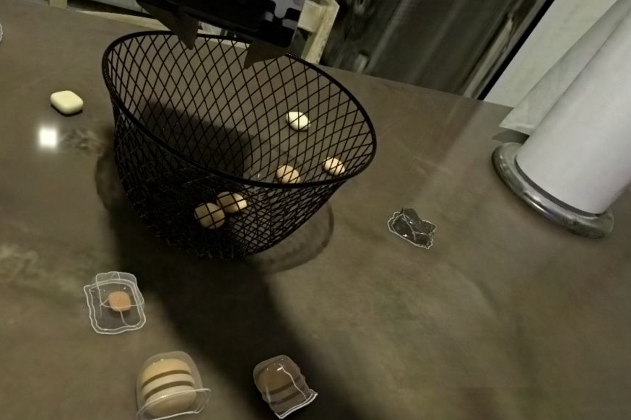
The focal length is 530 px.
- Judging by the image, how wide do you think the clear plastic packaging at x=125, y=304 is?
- Around 0.034 m.
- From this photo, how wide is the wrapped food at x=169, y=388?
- Around 0.035 m.
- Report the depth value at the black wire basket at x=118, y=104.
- Around 0.297 m.
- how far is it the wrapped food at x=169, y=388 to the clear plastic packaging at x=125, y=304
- Around 0.067 m.
